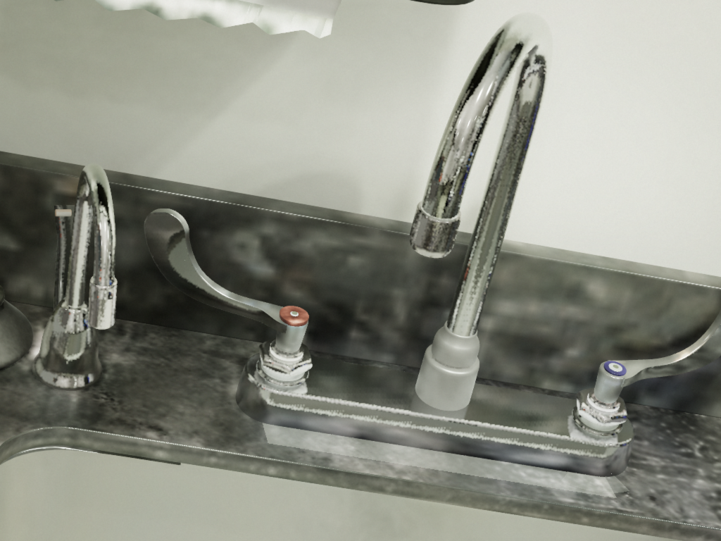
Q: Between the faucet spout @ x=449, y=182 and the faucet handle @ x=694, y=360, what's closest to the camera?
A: the faucet spout
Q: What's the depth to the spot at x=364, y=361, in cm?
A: The spot at x=364, y=361 sits about 99 cm away.
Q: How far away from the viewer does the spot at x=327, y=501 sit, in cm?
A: The depth is 90 cm.
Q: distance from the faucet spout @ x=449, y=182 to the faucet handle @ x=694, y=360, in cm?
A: That's roughly 31 cm.
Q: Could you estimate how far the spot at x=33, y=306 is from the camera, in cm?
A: I'd say 96 cm.
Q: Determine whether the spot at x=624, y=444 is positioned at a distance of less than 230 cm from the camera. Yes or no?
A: yes
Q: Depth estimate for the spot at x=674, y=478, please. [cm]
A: Its depth is about 94 cm.
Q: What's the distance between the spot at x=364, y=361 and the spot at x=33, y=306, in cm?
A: Best guess: 22 cm.
